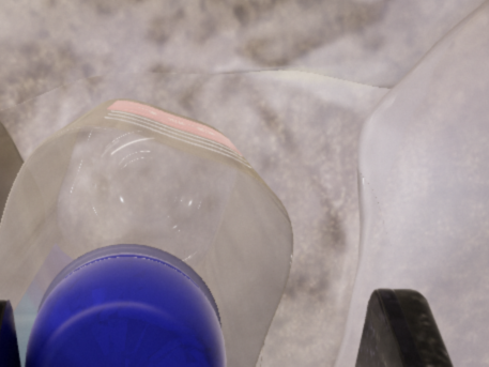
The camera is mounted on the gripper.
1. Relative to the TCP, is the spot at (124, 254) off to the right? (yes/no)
no
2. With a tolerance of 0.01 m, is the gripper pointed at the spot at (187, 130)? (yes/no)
no
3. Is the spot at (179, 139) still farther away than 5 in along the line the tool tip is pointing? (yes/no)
no
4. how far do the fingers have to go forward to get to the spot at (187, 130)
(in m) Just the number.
0.102
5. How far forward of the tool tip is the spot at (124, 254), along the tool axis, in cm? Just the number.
1.5
